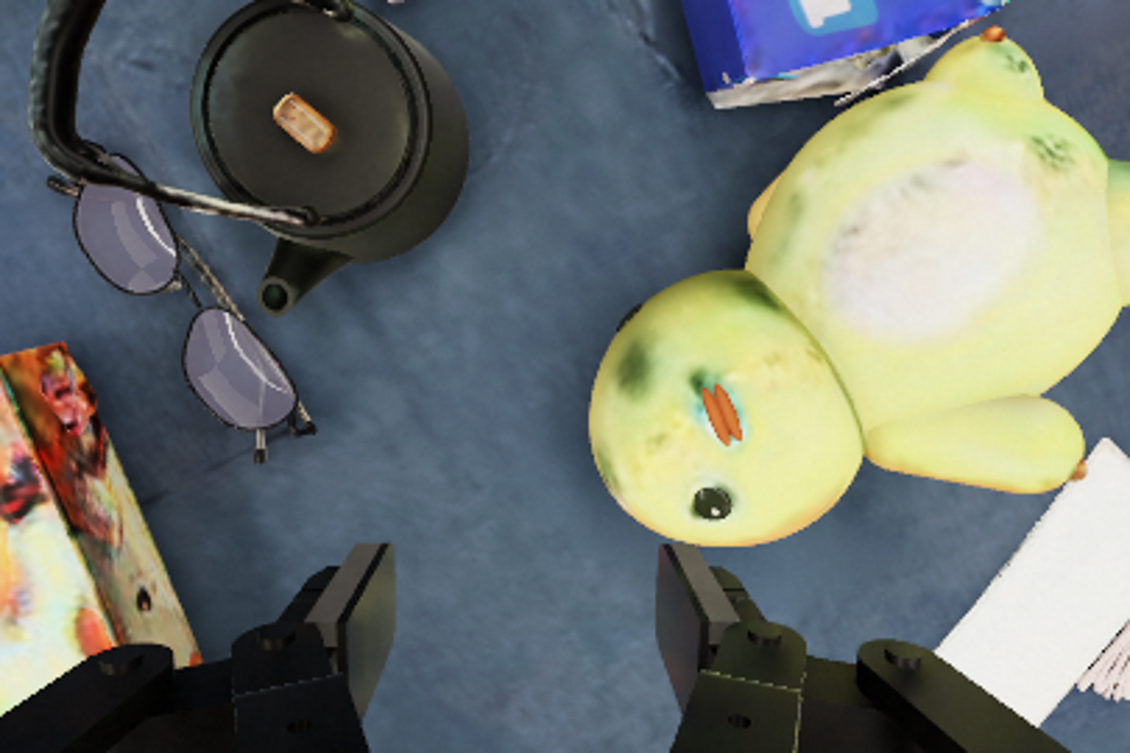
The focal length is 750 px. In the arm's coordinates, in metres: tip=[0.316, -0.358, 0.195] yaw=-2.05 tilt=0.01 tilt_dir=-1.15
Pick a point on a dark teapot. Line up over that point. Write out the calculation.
Dark teapot: at (54, 82)
Spot straight below the gripper: (529, 417)
Gap right in the picture: about -0.141 m
Gap up in the picture: about 0.116 m
Picture right, in the arm's axes = (cos(yaw), sin(yaw)) = (cos(-2.05), sin(-2.05)) = (-0.461, -0.887)
Picture up, in the arm's axes = (-sin(yaw), cos(yaw)) = (0.887, -0.461)
Move = gap right * picture right + gap up * picture up = -0.141 * (-0.461, -0.887) + 0.116 * (0.887, -0.461) = (0.168, 0.072) m
New position = tip + move = (0.316, -0.358) + (0.168, 0.072) = (0.484, -0.286) m
Length of the move = sqrt(0.168^2 + 0.072^2) = 0.183 m
Lined up already (within 0.02 m)? 0.183 >= 0.02, so no
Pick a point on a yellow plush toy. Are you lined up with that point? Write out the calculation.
Yellow plush toy: at (726, 439)
Spot straight below the gripper: (529, 417)
Gap right in the picture: about 0.061 m
Gap up in the picture: about 0.015 m (measured parallel to the ground, though from here the point appears below the landing spot)
Picture right, in the arm's axes = (cos(yaw), sin(yaw)) = (cos(-2.05), sin(-2.05)) = (-0.461, -0.887)
Picture up, in the arm's axes = (-sin(yaw), cos(yaw)) = (0.887, -0.461)
Move = gap right * picture right + gap up * picture up = 0.061 * (-0.461, -0.887) + 0.015 * (0.887, -0.461) = (-0.015, -0.061) m
New position = tip + move = (0.316, -0.358) + (-0.015, -0.061) = (0.301, -0.419) m
Length of the move = sqrt((-0.015)^2 + (-0.061)^2) = 0.063 m
Lined up (within 0.02 m)? 0.063 >= 0.02, so no
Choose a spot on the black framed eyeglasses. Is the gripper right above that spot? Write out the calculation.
Black framed eyeglasses: at (224, 344)
Spot straight below the gripper: (529, 417)
Gap right in the picture: about -0.120 m
Gap up in the picture: about 0.032 m
Picture right, in the arm's axes = (cos(yaw), sin(yaw)) = (cos(-2.05), sin(-2.05)) = (-0.461, -0.887)
Picture up, in the arm's axes = (-sin(yaw), cos(yaw)) = (0.887, -0.461)
Move = gap right * picture right + gap up * picture up = -0.120 * (-0.461, -0.887) + 0.032 * (0.887, -0.461) = (0.084, 0.092) m
New position = tip + move = (0.316, -0.358) + (0.084, 0.092) = (0.400, -0.266) m
Length of the move = sqrt(0.084^2 + 0.092^2) = 0.125 m
Lined up (within 0.02 m)? 0.125 >= 0.02, so no
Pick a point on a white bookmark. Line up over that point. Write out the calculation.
White bookmark: at (1039, 628)
Spot straight below the gripper: (529, 417)
Gap right in the picture: about 0.244 m
Gap up in the picture: about -0.099 m
Picture right, in the arm's axes = (cos(yaw), sin(yaw)) = (cos(-2.05), sin(-2.05)) = (-0.461, -0.887)
Picture up, in the arm's axes = (-sin(yaw), cos(yaw)) = (0.887, -0.461)
Move = gap right * picture right + gap up * picture up = 0.244 * (-0.461, -0.887) + (-0.099) * (0.887, -0.461) = (-0.200, -0.171) m
New position = tip + move = (0.316, -0.358) + (-0.200, -0.171) = (0.116, -0.529) m
Length of the move = sqrt((-0.200)^2 + (-0.171)^2) = 0.263 m
Lined up already (within 0.02 m)? 0.263 >= 0.02, so no
